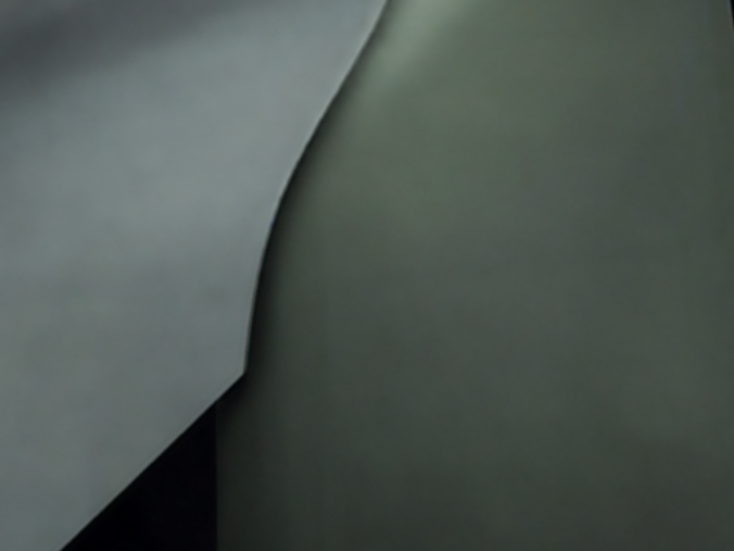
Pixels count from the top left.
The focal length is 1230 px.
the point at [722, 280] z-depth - 17.8 cm
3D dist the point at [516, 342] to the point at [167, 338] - 4.8 cm
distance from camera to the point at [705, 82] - 18.7 cm
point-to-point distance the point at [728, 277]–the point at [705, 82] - 3.1 cm
